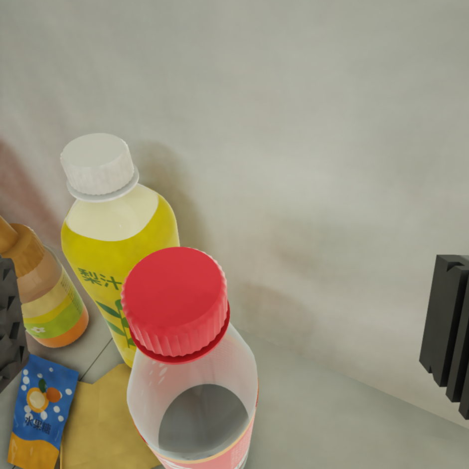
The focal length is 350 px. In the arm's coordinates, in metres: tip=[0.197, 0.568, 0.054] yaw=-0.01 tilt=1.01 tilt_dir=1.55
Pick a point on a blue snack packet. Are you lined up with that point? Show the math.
Blue snack packet: pixel (42, 446)
Going straight down, the gripper lands at: (232, 433)
Error right in the image: about -0.137 m
Error up in the image: about 0.025 m (measured parallel to the ground, though from here the point appears below the landing spot)
Image right, in the arm's axes = (cos(yaw), sin(yaw)) = (cos(-0.01), sin(-0.01)) = (1.000, -0.010)
Image up, in the arm's axes = (-sin(yaw), cos(yaw)) = (0.010, 1.000)
Move = error right * image right + error up * image up = -0.137 * (1.000, -0.010) + 0.025 * (0.010, 1.000) = (-0.137, 0.026) m
Goal = tip + move = (0.197, 0.568) + (-0.137, 0.026) = (0.060, 0.594) m
Distance to move = sqrt((-0.137)^2 + 0.026^2) = 0.139 m
Lined up (within 0.02 m)? 0.139 >= 0.02, so no
